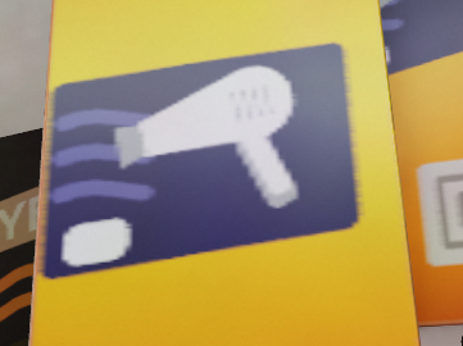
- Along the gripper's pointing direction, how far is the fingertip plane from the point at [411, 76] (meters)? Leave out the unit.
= 0.07
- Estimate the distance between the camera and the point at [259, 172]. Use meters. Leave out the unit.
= 0.12
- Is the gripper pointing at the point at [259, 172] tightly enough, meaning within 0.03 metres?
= yes
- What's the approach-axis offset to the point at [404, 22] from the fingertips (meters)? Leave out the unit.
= 0.08
